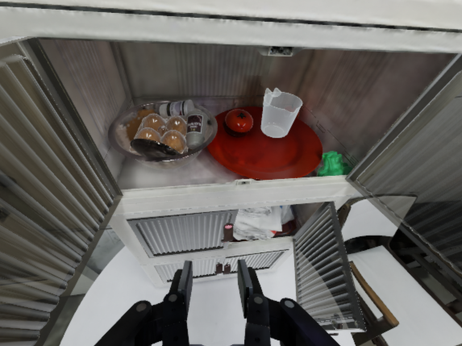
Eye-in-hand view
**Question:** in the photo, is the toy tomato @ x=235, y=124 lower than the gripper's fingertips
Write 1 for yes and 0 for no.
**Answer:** 0.

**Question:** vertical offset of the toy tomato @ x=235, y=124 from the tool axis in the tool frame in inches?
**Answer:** Estimate: 6.6 inches up.

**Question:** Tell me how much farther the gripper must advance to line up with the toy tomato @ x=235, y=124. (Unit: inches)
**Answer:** About 9.9 inches along the axis.

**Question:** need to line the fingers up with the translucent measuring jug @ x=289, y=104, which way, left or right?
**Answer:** Pretty sure it's right.

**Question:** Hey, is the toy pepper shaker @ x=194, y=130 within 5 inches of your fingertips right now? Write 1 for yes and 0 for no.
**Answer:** 0

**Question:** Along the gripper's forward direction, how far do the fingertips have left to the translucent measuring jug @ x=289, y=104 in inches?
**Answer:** The translucent measuring jug @ x=289, y=104: 10.4 inches.

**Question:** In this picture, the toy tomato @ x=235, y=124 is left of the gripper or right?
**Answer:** For the toy tomato @ x=235, y=124, it's right.

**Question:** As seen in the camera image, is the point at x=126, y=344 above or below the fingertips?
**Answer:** The point at x=126, y=344 appears below the fingertips in the camera image.

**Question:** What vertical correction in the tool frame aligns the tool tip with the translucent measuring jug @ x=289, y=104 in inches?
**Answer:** About 8.6 inches up.

